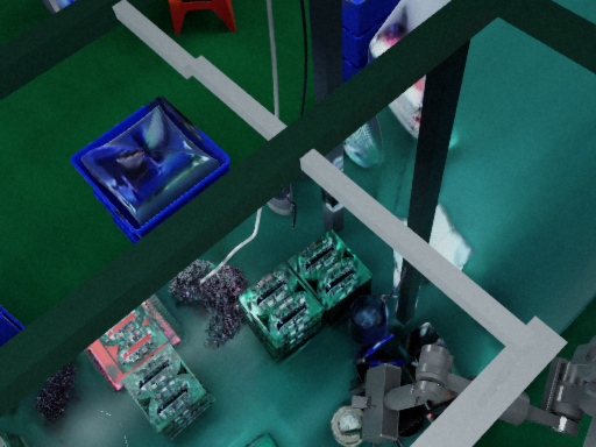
lens-to-dark blue canister seen at (370, 317) distance:
5.2ft
camera range to the green circuit board seen at (122, 336):
5.7ft
depth of the surface at (345, 185):
2.0ft
